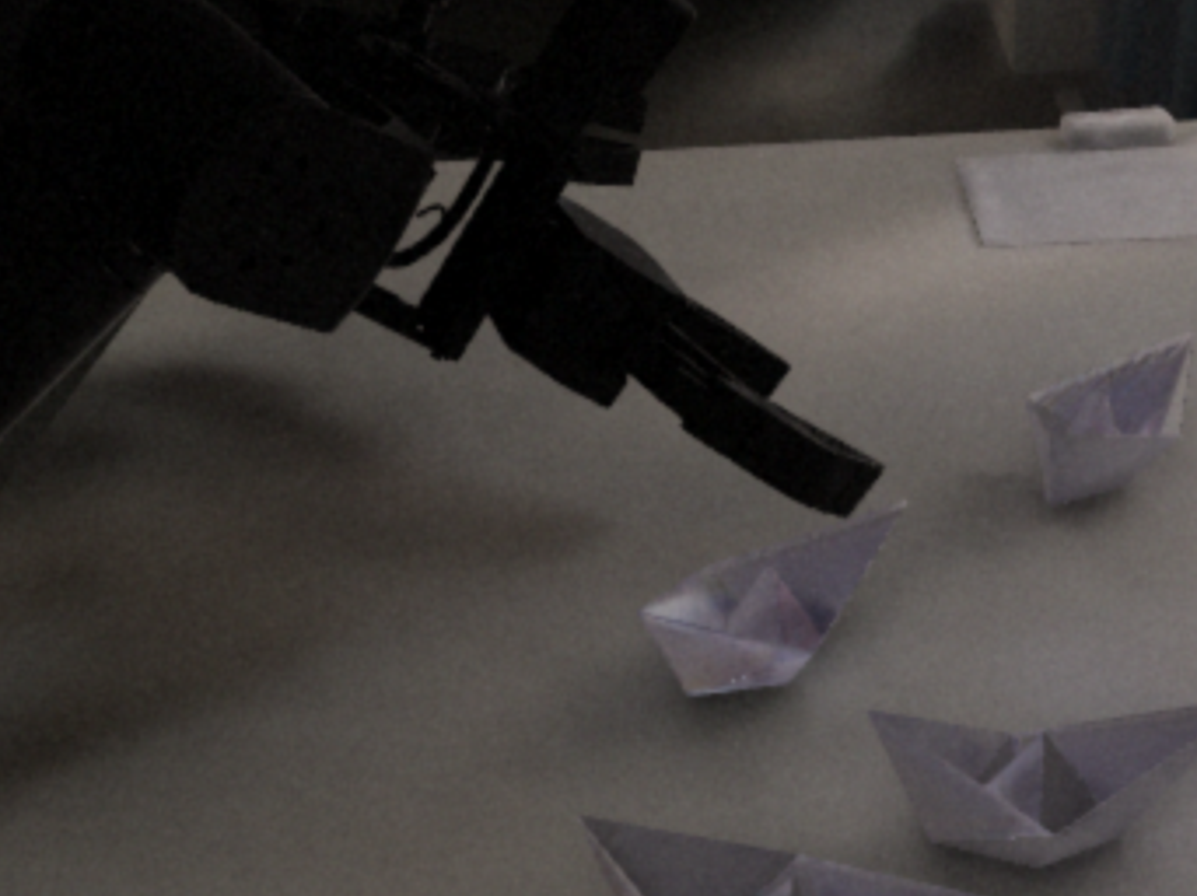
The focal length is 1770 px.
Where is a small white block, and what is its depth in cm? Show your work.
Pixel: (1160, 131)
Edges: (1060, 132), (1171, 123)
Size in the image = sqrt((1171 - 1060)**2 + (132 - 123)**2) = 111 px
True size ~ 9.6 cm
Depth = focal length * true size / size in the image = 1770 * 9.6 / 111 = 153.1 cm
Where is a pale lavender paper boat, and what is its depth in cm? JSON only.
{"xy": [995, 785], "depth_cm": 76.1}
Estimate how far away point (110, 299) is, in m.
0.609
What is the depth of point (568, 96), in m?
0.680
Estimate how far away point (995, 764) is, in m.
0.798
